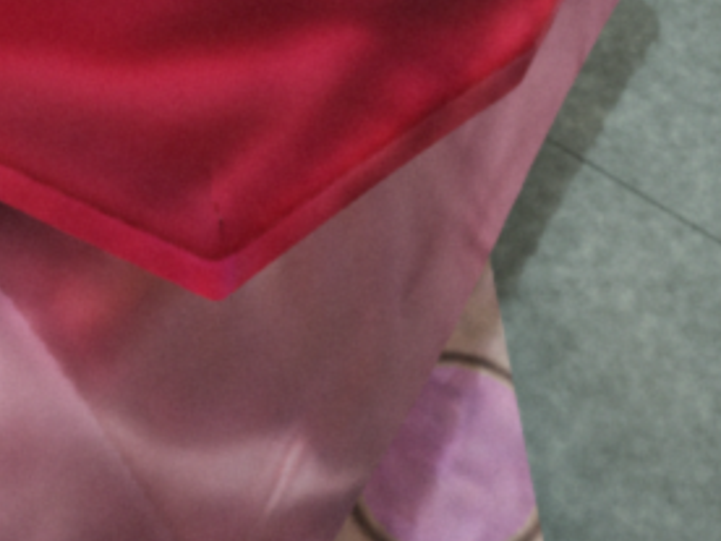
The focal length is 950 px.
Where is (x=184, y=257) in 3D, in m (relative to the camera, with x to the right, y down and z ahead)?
(-0.025, -0.002, 0.141)

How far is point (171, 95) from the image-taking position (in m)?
0.146

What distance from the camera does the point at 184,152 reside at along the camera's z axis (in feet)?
0.462

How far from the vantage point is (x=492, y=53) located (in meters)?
0.163

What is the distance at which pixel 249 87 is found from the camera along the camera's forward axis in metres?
0.149

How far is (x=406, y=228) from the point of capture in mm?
276

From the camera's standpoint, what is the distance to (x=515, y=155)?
35.7 centimetres

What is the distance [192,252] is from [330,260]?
10.7 cm

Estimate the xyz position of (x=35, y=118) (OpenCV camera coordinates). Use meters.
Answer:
(-0.046, -0.022, 0.142)

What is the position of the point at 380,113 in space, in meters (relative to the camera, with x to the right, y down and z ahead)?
(0.003, -0.025, 0.151)

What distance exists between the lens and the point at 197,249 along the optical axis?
0.138 meters

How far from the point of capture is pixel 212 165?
14.0 centimetres

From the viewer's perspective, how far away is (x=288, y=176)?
0.142 m
